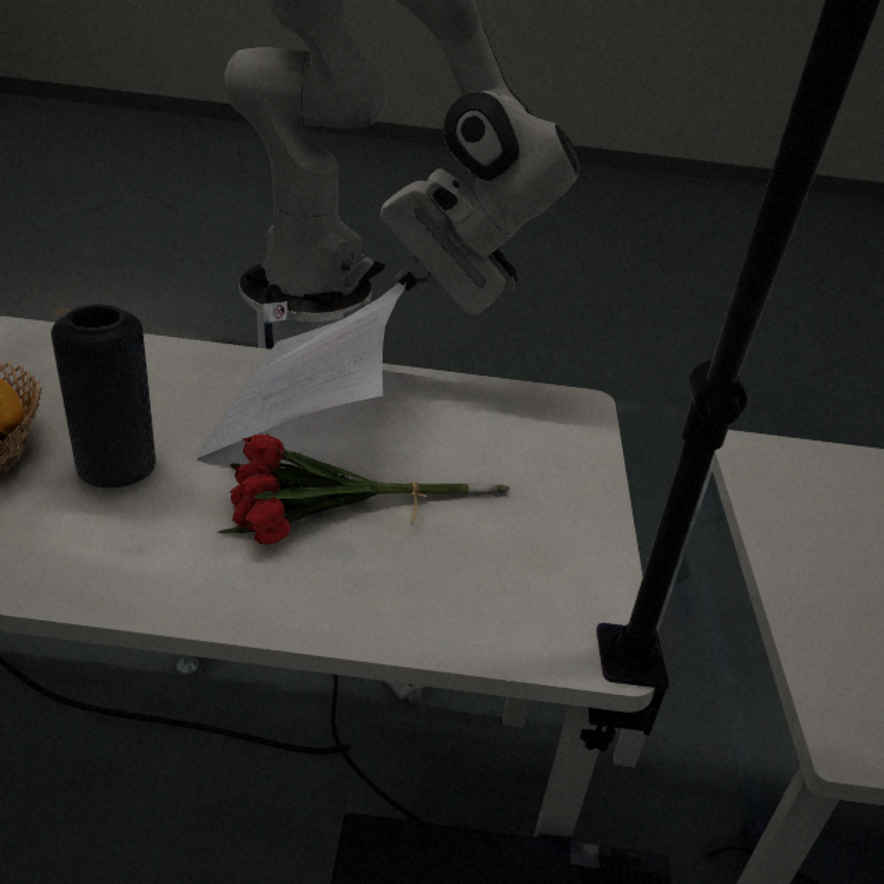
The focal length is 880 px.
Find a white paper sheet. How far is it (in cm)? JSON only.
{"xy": [316, 366], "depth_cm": 114.4}
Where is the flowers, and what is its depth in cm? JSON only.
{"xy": [253, 493], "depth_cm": 97.9}
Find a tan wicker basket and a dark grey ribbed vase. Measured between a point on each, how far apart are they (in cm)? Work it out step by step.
Tan wicker basket: at (17, 442), depth: about 104.6 cm
Dark grey ribbed vase: at (113, 377), depth: about 97.2 cm
Difference in the image plane: about 16.0 cm
Depth difference = 104.6 - 97.2 = 7.4 cm
Total distance = sqrt(difference in the image plane^2 + depth difference^2) = sqrt(16.0^2 + 7.4^2) = 17.6 cm
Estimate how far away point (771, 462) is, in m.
1.243
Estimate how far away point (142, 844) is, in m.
1.469
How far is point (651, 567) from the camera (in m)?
0.834
